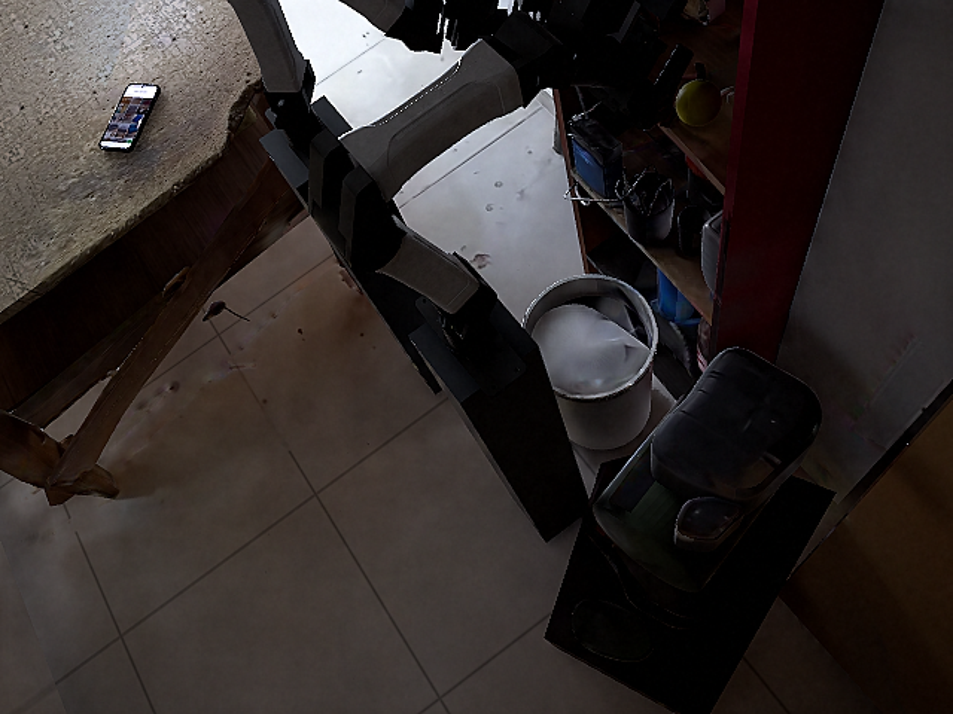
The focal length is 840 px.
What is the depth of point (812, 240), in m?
1.33
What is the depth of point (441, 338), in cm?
122.4
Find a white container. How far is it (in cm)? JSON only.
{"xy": [621, 409], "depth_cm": 185.7}
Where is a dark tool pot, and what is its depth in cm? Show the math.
Location: (657, 223)
Edge pixels: (624, 212), (674, 197)
Span in the image = √((674 − 624)² + (212 − 197)²) = 52 px
True span ≈ 10.1 cm
Distance = focal length × true span / span in the image = 840 × 10.1 / 52 = 163.2 cm
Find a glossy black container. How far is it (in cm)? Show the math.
Location: (709, 490)
Edge pixels: (635, 561), (786, 371)
Span in the image = √((786 − 635)² + (561 − 371)²) = 243 px
True span ≈ 45.9 cm
Distance = focal length × true span / span in the image = 840 × 45.9 / 243 = 158.7 cm
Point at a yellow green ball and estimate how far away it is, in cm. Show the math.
Location: (696, 103)
Edge pixels: (683, 87), (714, 118)
Span in the image = √((714 − 683)² + (118 − 87)²) = 44 px
True span ≈ 6.0 cm
Distance = focal length × true span / span in the image = 840 × 6.0 / 44 = 114.5 cm
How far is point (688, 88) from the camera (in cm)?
114.2
